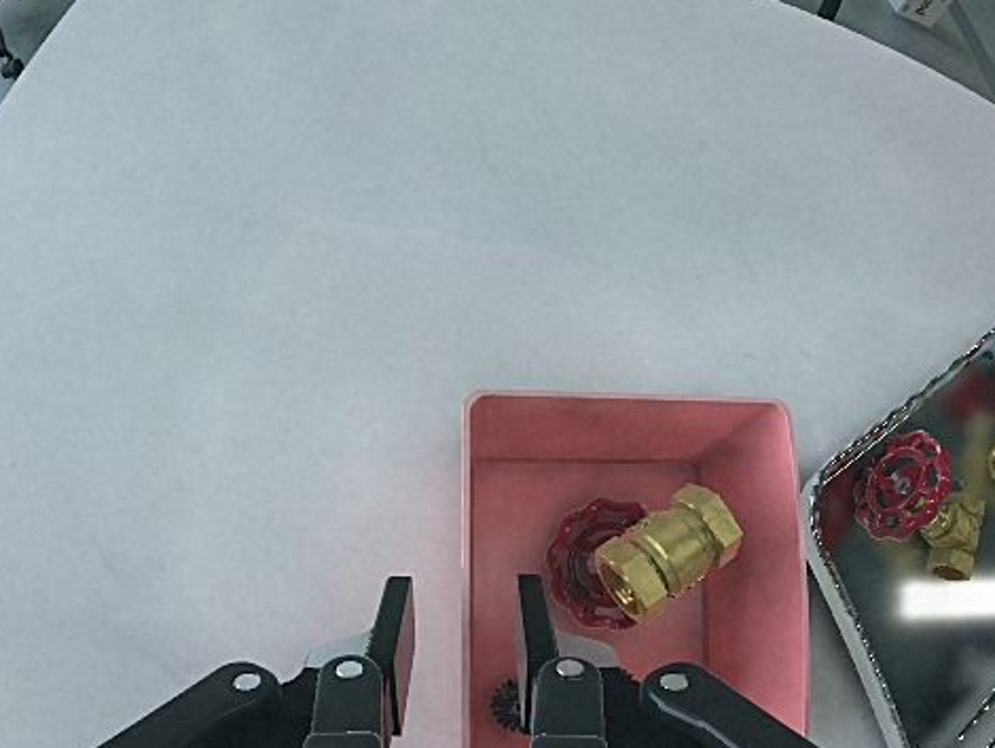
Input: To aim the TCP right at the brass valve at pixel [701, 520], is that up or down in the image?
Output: up
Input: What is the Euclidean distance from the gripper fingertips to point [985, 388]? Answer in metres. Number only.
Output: 0.315
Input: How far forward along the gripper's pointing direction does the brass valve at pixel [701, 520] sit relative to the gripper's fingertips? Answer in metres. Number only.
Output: 0.014
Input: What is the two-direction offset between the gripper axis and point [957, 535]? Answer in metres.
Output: 0.215 right, 0.020 down
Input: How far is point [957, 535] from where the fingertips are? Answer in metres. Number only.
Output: 0.223
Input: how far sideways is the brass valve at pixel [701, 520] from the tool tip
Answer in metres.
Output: 0.065 right
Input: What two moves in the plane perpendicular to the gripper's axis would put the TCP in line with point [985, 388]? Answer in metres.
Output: 0.287 right, 0.033 up
